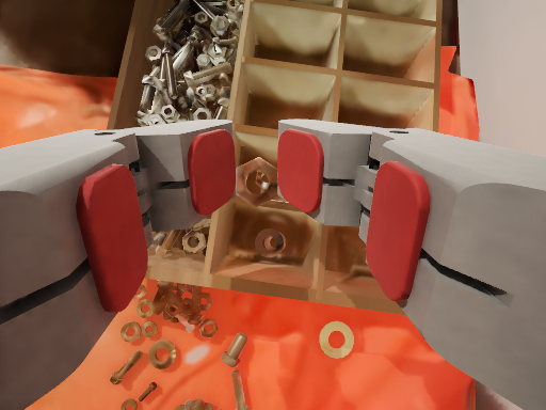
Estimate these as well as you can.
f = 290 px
[request] Of the surface at (401,236) and the piled rusty nut at (204,330), which lies nearer to the camera?
[reply] the surface at (401,236)
[request] From this vantage point, how far off is the surface at (221,82)? (Unit: centimeters)
[reply] 19.9cm
[request] Estimate how far from the lens the stubby metal bolt at (239,340) is. (Unit: centimeters)
[reply] 19.0cm
[request] If I'm looking through this camera, how far away is the metal fastener at (226,43)? (Unit: centimeters)
[reply] 19.4cm
